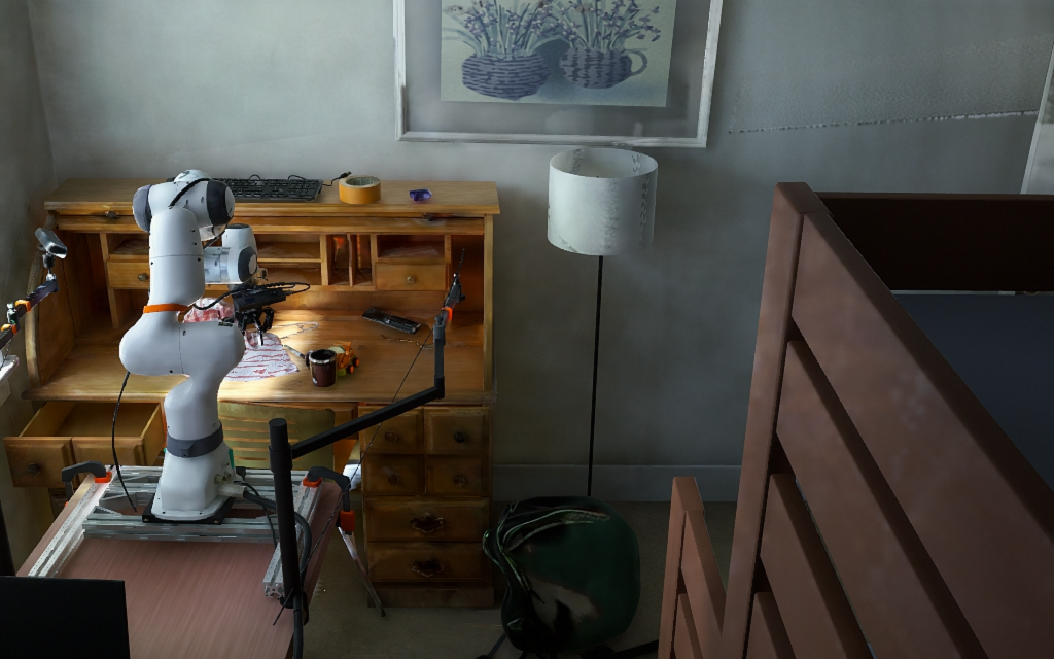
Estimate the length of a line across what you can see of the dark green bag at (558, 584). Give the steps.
Real size ≈ 43.4 cm
Edges: (558, 496), (558, 653)
Size in pixels = 653 - 496 = 157 px
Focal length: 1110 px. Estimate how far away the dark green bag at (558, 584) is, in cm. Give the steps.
Depth = focal length * real size / size in pixels = 1110 * 43.4 / 157 = 306.8 cm
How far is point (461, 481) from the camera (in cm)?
308.6
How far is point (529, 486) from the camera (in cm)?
379.0
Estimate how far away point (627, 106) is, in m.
3.240
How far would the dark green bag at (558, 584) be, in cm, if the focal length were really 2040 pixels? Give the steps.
Depth = focal length * real size / size in pixels = 2040 * 43.4 / 157 = 563.9 cm
